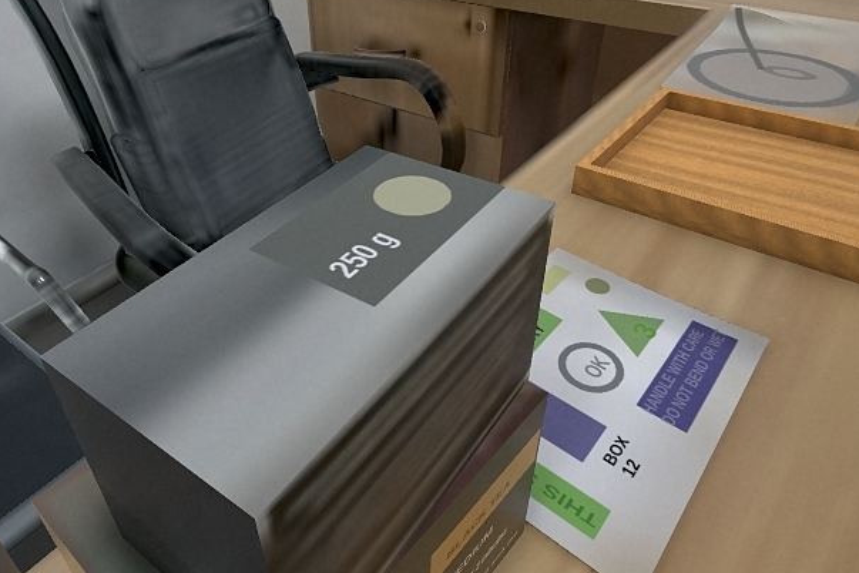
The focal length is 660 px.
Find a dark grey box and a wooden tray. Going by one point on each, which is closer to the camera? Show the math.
Dark grey box: pixel (319, 347), depth ≈ 15.6 cm
Wooden tray: pixel (831, 137), depth ≈ 55.0 cm
Compare the depths: 15.6 < 55.0
Answer: dark grey box
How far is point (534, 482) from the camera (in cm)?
31.4
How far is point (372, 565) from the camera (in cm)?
17.8
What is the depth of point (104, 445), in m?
0.161
